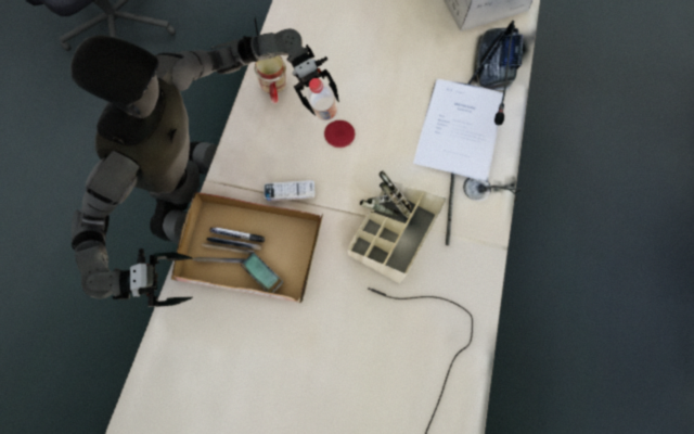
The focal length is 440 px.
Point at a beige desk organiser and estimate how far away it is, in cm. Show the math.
Pixel: (383, 253)
Edges: (373, 269), (416, 188)
Span in the image = sqrt((416 - 373)^2 + (269 - 188)^2) = 92 px
True span ≈ 23.6 cm
Depth = focal length * true span / span in the image = 440 * 23.6 / 92 = 112.9 cm
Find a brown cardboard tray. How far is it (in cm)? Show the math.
Pixel: (290, 247)
Edges: (181, 235), (313, 258)
Span in the image = sqrt((313 - 181)^2 + (258 - 235)^2) = 134 px
True span ≈ 33.9 cm
Depth = focal length * true span / span in the image = 440 * 33.9 / 134 = 111.3 cm
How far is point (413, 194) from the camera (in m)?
1.166
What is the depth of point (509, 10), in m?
1.392
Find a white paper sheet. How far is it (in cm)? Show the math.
Pixel: (461, 151)
Edges: (424, 119), (496, 137)
Span in the image = sqrt((496 - 424)^2 + (137 - 119)^2) = 74 px
True span ≈ 21.1 cm
Depth = focal length * true span / span in the image = 440 * 21.1 / 74 = 125.5 cm
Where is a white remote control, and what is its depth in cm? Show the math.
Pixel: (284, 194)
Edges: (264, 192), (314, 189)
Span in the image = sqrt((314 - 264)^2 + (192 - 189)^2) = 50 px
True span ≈ 13.3 cm
Depth = focal length * true span / span in the image = 440 * 13.3 / 50 = 117.0 cm
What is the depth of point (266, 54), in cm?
108.4
